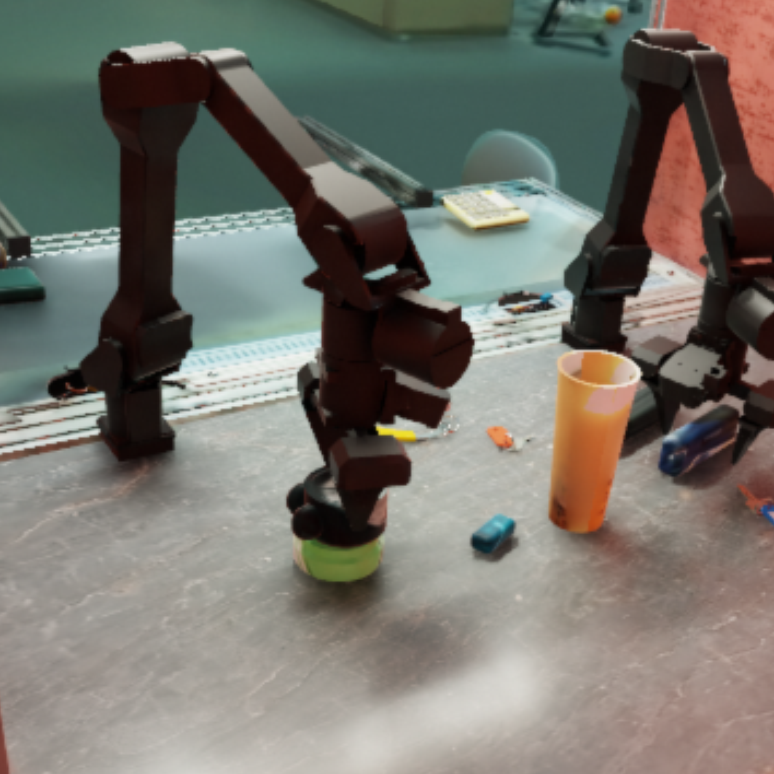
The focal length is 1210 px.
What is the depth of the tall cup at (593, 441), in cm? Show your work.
Actual size ≈ 17.9 cm
Edges: (588, 531), (600, 350)
Apparent size = √((600 - 588)² + (531 - 350)²) = 181 px
Depth = focal length · actual size / apparent size = 1210 · 17.9 / 181 = 119.7 cm
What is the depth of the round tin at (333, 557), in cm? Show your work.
Actual size ≈ 8.1 cm
Edges: (293, 557), (382, 559)
Apparent size = √((382 - 293)² + (559 - 557)²) = 89 px
Depth = focal length · actual size / apparent size = 1210 · 8.1 / 89 = 110.1 cm
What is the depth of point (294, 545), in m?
1.103
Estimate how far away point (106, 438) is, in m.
1.252
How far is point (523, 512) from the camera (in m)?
1.222
